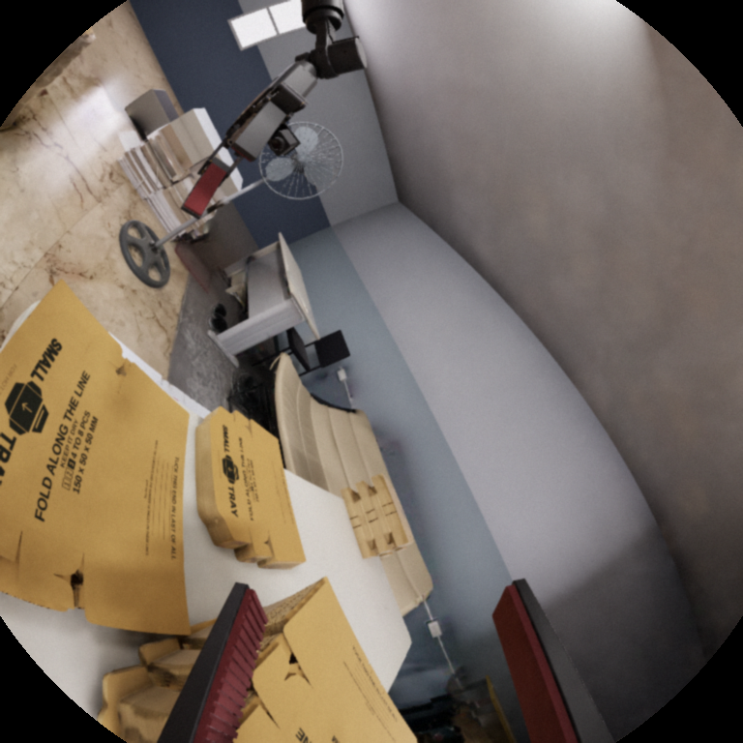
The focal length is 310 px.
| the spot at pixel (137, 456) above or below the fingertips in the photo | above |
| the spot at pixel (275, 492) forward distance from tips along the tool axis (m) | 0.340 |
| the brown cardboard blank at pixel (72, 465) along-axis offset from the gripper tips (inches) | 1.8 |
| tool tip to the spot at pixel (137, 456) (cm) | 25.0 |
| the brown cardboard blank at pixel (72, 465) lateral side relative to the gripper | left |
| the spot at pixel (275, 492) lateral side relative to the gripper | left |
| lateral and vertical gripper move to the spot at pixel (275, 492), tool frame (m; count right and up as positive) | [-0.168, -0.216] |
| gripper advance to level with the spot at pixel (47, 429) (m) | 0.042 |
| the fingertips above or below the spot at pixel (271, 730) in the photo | above |
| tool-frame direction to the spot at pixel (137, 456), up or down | down |
